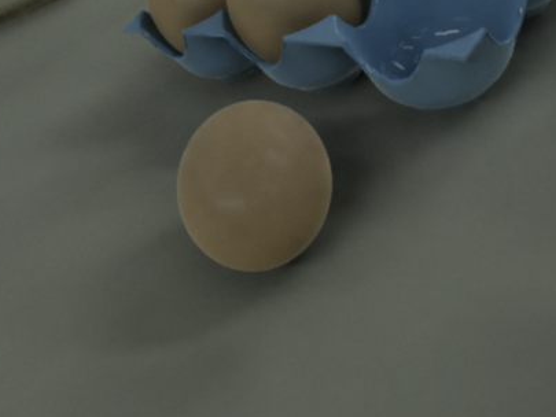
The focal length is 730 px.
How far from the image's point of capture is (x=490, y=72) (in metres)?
0.20

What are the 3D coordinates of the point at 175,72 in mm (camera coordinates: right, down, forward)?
(-44, -57, 307)

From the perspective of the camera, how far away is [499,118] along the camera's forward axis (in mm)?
213

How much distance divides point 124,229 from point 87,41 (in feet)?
0.55

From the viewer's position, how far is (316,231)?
0.18 m

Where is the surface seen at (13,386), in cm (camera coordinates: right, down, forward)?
(-7.2, 4.9, 19.6)

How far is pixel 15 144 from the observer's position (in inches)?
12.07

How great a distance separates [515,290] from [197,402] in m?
0.08

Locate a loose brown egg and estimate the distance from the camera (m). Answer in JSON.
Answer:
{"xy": [261, 222], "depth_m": 0.171}

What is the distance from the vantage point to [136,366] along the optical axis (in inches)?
7.34

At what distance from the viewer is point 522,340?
15.6 cm

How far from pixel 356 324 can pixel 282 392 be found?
24 mm

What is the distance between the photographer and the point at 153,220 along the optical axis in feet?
0.76

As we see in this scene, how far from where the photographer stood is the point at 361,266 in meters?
0.19

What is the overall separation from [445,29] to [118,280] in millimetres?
129
